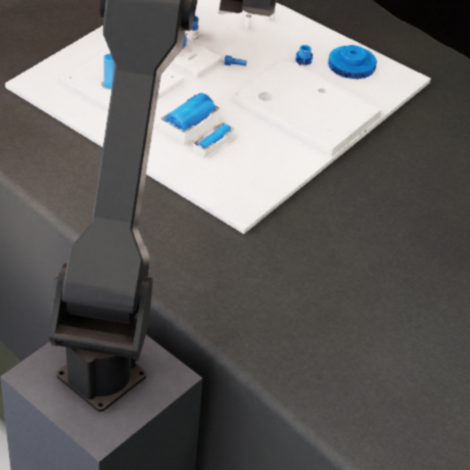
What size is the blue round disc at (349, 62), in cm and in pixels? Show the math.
Real size ~ 6.3 cm
Endpoints: (328, 62), (377, 62)
Size in the image = 377 - 328 = 49 px
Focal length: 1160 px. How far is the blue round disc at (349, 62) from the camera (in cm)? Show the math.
Distance from the camera = focal length * real size / size in the image = 1160 * 6.3 / 49 = 149.1 cm
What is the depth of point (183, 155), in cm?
136.6
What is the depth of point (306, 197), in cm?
133.3
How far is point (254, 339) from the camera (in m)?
1.177
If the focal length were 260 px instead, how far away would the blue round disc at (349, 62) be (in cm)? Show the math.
Distance from the camera = focal length * real size / size in the image = 260 * 6.3 / 49 = 33.4 cm
